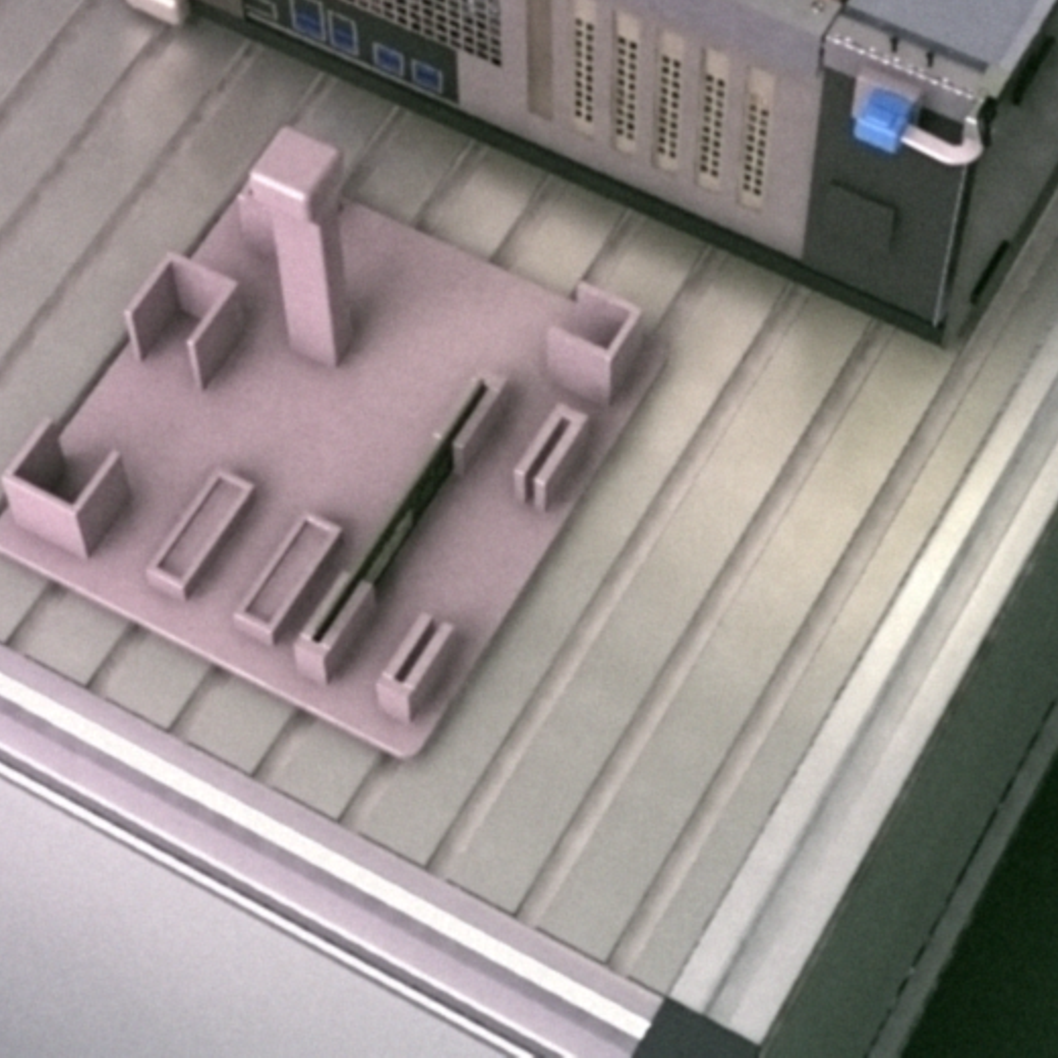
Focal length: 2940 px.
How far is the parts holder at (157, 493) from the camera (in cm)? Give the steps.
Real size ≈ 20.7 cm
Opposite edges: (126, 308), (538, 568)
Size in pixels = √((538 - 126)² + (568 - 308)²) = 487 px
Depth = focal length · real size / size in pixels = 2940 · 20.7 / 487 = 125.0 cm
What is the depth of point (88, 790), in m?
1.175
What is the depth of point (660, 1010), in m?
1.116
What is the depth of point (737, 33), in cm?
115.5
